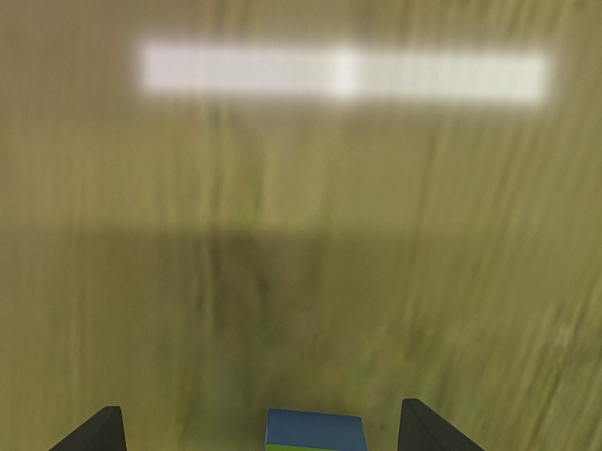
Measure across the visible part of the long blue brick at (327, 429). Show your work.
Actual size ≈ 3.2 cm
Edge pixels: (266, 429), (363, 429)
Apparent size = 363 - 266 = 97 px
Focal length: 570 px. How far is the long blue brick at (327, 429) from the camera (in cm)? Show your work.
Distance from the camera = focal length × actual size / apparent size = 570 × 3.2 / 97 = 18.8 cm
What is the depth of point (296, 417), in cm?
18.9
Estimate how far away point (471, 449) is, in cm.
8.5
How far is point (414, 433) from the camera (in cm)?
10.1
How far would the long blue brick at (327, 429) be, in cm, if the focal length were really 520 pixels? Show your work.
Distance from the camera = focal length × actual size / apparent size = 520 × 3.2 / 97 = 17.2 cm
